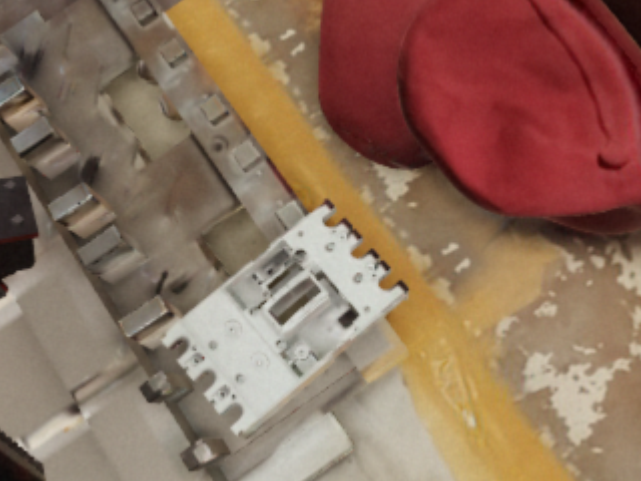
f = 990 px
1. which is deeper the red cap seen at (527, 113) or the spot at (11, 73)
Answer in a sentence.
Of the red cap seen at (527, 113) and the spot at (11, 73), the one with the larger depth is the spot at (11, 73).
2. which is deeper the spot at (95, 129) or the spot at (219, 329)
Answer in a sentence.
Of the spot at (95, 129) and the spot at (219, 329), the one with the larger depth is the spot at (95, 129).
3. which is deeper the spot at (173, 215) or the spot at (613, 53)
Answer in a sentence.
Of the spot at (173, 215) and the spot at (613, 53), the one with the larger depth is the spot at (173, 215).
